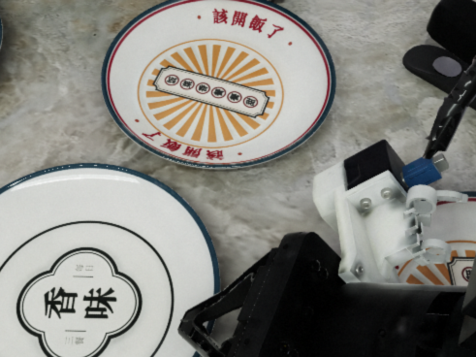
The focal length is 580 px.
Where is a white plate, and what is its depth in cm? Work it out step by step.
Pixel: (250, 106)
Endpoints: (101, 84), (336, 84)
Apparent size = 336 - 101 = 235 px
Real size ≈ 17.8 cm
Depth = focal length · real size / apparent size = 580 · 17.8 / 235 = 43.9 cm
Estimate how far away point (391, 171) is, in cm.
28.5
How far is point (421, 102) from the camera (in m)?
0.452
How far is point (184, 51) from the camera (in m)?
0.470
